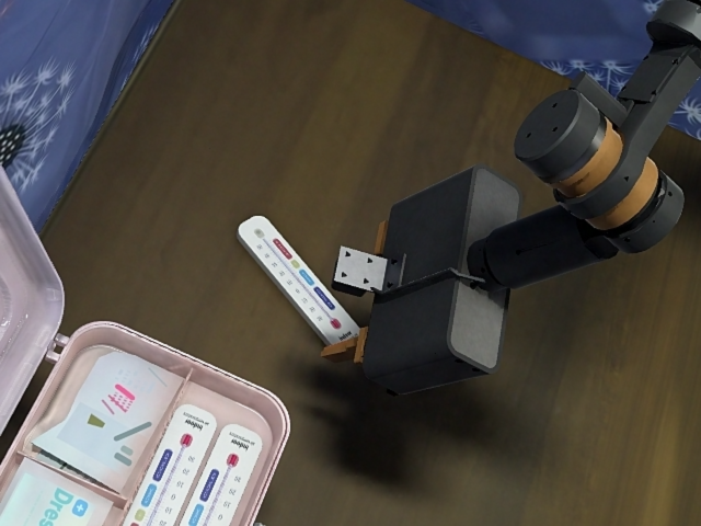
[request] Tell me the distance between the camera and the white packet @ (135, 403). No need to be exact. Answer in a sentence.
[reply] I'd estimate 96 cm.
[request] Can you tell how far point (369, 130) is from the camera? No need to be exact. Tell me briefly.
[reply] Maybe 128 cm.
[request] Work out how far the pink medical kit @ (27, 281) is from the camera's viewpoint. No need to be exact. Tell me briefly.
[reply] Maybe 95 cm.
